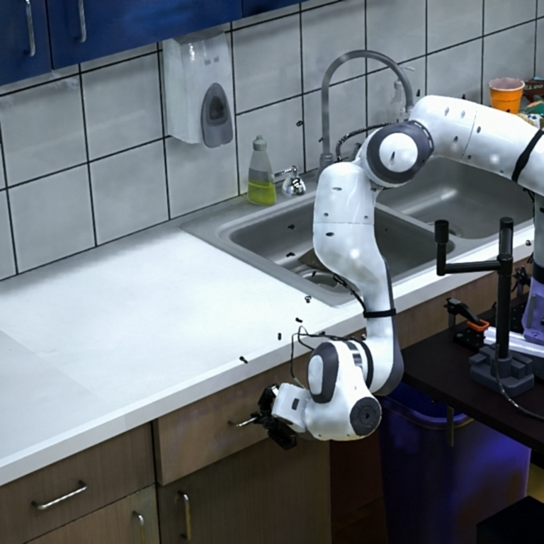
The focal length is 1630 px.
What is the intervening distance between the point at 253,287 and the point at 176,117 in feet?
1.455

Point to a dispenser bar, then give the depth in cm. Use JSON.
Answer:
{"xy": [222, 124], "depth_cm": 356.5}

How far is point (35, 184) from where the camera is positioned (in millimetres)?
3434

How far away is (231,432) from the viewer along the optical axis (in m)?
3.163

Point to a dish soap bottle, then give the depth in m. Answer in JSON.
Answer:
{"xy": [258, 183], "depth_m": 3.733}

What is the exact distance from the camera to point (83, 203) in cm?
353.2

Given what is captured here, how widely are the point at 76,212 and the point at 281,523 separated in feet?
2.627

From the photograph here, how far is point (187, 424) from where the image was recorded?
3079 mm

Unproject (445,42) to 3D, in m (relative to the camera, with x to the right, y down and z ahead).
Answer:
(0.436, -0.578, 4.097)

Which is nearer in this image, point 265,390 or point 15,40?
point 15,40

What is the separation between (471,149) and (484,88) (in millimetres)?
1364

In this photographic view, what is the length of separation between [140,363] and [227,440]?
229 mm

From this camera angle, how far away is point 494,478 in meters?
3.761

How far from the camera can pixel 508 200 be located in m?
3.943

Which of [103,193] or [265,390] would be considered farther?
[103,193]

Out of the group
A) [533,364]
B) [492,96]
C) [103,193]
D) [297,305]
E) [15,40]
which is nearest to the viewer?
[15,40]

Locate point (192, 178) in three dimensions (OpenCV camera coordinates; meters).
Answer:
(-0.181, -0.214, 3.709)

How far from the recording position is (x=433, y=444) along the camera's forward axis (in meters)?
3.603

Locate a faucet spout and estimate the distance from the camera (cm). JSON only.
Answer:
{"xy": [348, 55], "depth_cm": 371.3}

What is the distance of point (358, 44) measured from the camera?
12.815 ft
